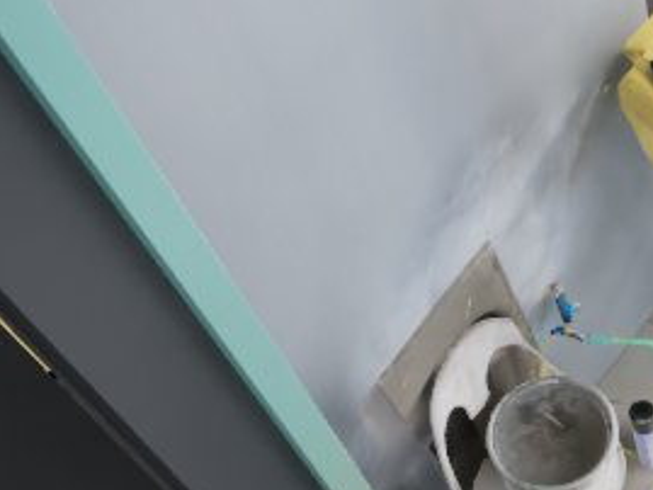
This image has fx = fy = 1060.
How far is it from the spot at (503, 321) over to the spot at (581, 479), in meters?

Roughly 0.37 meters in a straight line.

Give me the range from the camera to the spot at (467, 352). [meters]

The spot at (467, 352) sits about 2.20 meters away.

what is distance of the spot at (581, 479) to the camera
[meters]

2.07 meters, roughly.

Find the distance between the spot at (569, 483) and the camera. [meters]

The spot at (569, 483) sits about 2.07 meters away.

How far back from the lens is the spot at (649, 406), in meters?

About 2.09 meters.

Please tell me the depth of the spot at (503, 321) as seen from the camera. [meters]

It's about 2.24 meters away.

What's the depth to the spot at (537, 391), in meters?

That's 2.24 meters.

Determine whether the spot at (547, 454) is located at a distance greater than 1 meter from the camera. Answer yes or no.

Yes

